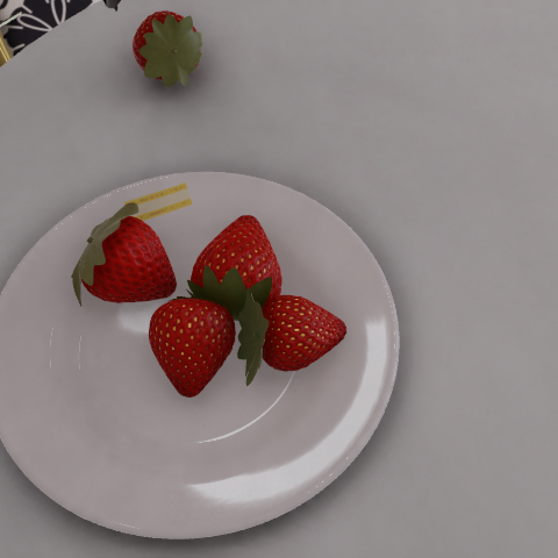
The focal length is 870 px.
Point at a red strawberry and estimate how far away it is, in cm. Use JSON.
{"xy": [140, 258], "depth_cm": 33.0}
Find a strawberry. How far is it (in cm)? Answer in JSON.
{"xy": [166, 47], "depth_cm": 40.3}
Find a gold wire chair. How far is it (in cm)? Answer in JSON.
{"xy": [0, 43], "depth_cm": 63.9}
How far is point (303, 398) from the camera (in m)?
0.327
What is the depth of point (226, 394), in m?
0.331
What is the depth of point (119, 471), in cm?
30.7
